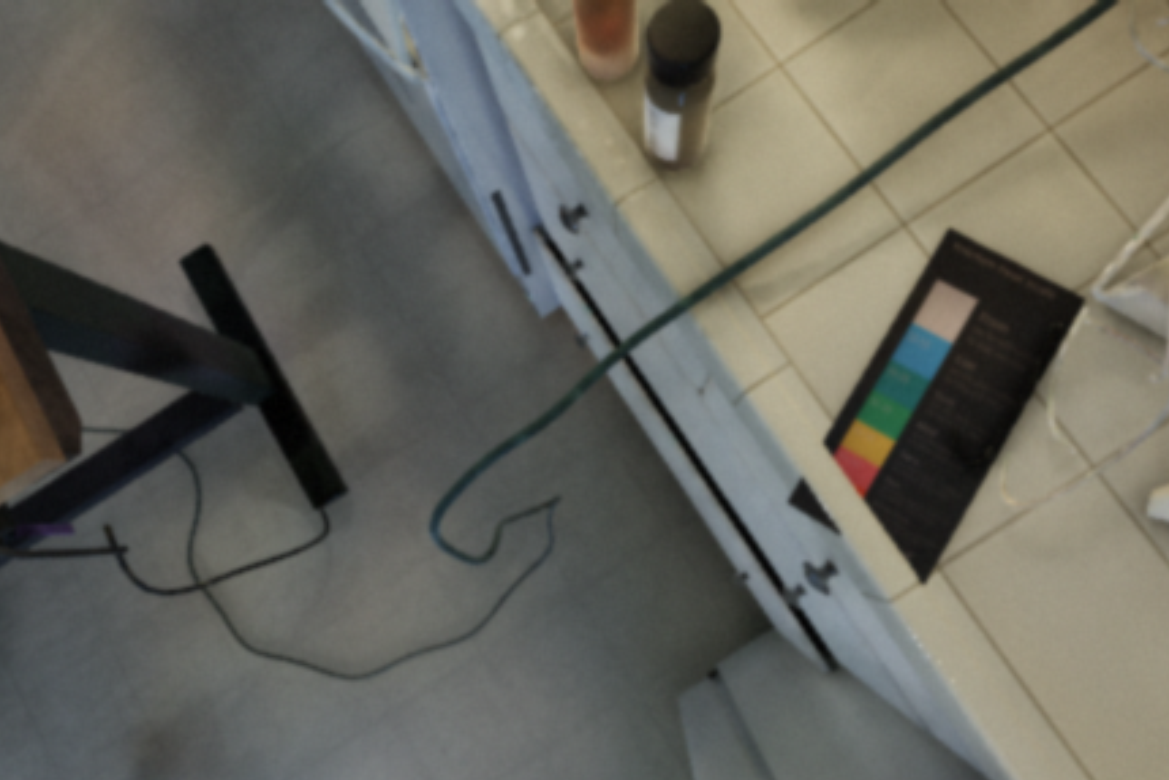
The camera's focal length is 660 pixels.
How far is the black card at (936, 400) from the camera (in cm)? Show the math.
Physical size ≈ 19.0 cm
Opposite edges: (872, 515), (1016, 261)
Size in pixels = √((1016 − 872)² + (515 − 261)²) = 292 px
Depth = focal length × physical size ÷ size in pixels = 660 × 19.0 ÷ 292 = 42.9 cm
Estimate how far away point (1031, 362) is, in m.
0.42
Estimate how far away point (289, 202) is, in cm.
150.1
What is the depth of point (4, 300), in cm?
73.5
